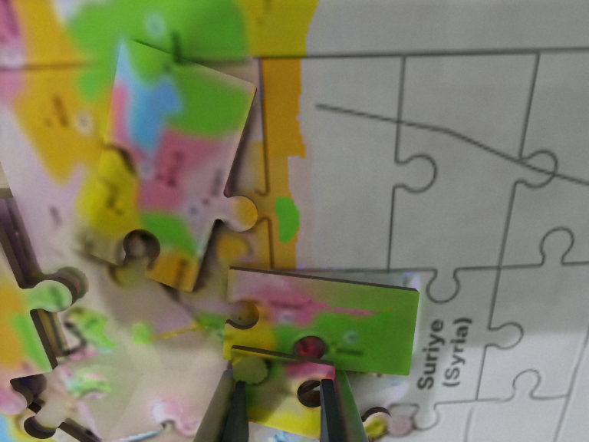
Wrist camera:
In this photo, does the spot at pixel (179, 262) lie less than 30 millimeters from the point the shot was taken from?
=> Nope
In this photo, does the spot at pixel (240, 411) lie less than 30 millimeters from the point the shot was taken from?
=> Nope
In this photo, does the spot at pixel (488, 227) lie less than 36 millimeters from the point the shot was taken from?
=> Nope
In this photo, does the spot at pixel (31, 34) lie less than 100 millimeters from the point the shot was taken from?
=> Yep
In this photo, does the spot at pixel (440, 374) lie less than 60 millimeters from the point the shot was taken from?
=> Nope
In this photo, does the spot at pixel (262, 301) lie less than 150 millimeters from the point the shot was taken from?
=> Yep
